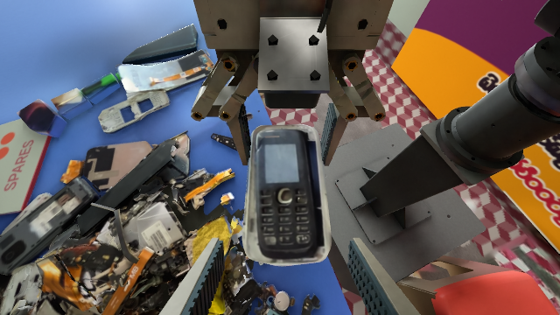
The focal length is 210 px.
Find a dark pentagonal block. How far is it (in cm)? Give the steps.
Location: (42, 119)
Opposite edges: (27, 105), (60, 136)
Size in the image = sqrt((60 - 27)^2 + (136 - 105)^2) = 45 px
Actual size: about 7.4 cm
Distance = focal length * actual size / size in the image = 210 * 7.4 / 45 = 34.5 cm
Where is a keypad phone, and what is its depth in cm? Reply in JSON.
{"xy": [302, 220], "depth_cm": 16.0}
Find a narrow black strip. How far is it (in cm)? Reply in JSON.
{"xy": [220, 138], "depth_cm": 32.4}
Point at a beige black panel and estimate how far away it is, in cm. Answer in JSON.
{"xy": [102, 164], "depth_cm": 30.7}
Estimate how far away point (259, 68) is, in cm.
8.0
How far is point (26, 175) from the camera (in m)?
0.295
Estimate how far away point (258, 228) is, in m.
0.157
